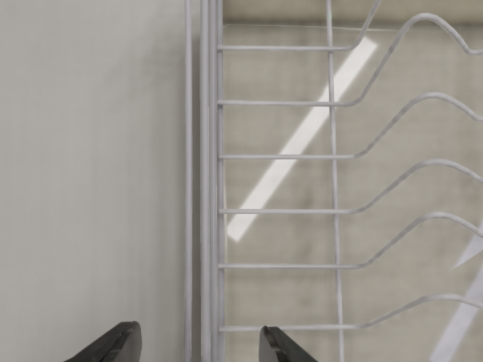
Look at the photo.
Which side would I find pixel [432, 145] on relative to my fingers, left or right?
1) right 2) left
1

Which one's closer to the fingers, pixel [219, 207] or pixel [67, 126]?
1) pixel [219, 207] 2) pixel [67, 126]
1

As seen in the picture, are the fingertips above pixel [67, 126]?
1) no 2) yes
1

